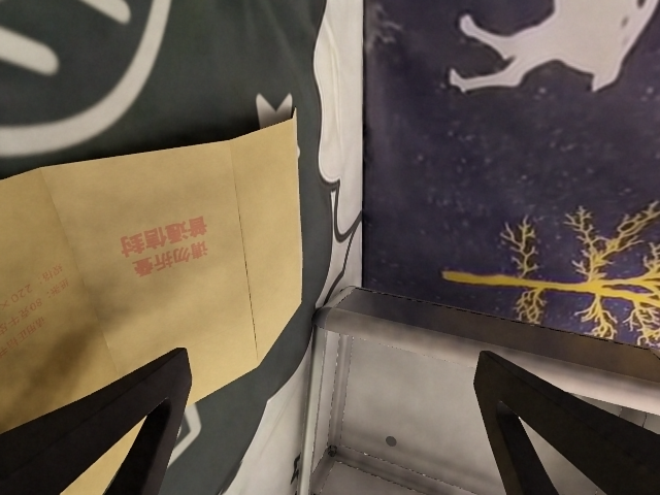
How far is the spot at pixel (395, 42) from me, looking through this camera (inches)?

12.4 inches.

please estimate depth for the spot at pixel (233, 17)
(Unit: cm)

16.1 centimeters.

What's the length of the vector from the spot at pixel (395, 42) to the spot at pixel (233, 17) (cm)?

19.8 centimeters.

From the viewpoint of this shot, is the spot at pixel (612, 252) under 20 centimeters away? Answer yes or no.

No.

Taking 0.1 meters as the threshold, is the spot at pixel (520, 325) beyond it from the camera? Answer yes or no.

Yes.

